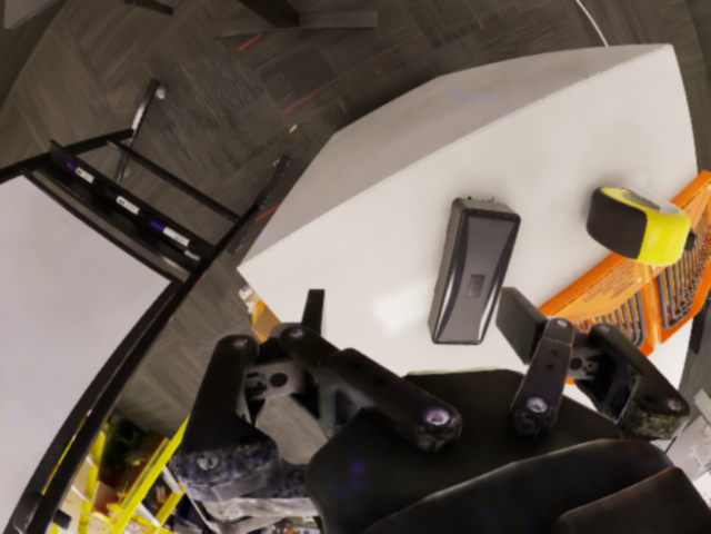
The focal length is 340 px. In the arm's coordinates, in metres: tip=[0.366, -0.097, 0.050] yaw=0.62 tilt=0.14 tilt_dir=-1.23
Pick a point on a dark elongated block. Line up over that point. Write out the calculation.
Dark elongated block: at (473, 306)
Where the gripper would land: (394, 222)
Offset right in the picture ≈ 0.067 m
Offset up in the picture ≈ -0.058 m
Picture right, in the arm's axes = (cos(yaw), sin(yaw)) = (cos(0.62), sin(0.62)) = (0.814, 0.581)
Picture up, in the arm's axes = (-sin(yaw), cos(yaw)) = (-0.581, 0.814)
Move = offset right × picture right + offset up × picture up = 0.067 × (0.814, 0.581) + (-0.058) × (-0.581, 0.814) = (0.088, -0.008) m
Target = tip + move = (0.366, -0.097) + (0.088, -0.008) = (0.454, -0.105) m
Distance to move = √(0.088² + (-0.008)²) = 0.088 m
Lined up already (within 0.02 m)? 0.088 ≥ 0.02, so no
